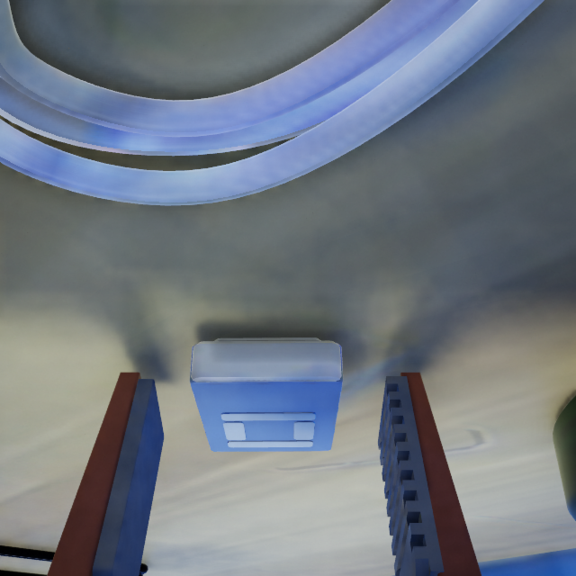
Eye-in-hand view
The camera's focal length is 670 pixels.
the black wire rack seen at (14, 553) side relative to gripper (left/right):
Left
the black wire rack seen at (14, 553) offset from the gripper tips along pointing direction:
2.7 in
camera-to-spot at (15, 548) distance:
11.9 in
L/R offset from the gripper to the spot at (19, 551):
Left: 4.6 in
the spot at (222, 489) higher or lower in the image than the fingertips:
Lower
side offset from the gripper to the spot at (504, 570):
Right: 4.4 in
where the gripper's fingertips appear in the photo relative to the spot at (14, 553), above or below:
Above
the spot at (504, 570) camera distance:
13.2 in
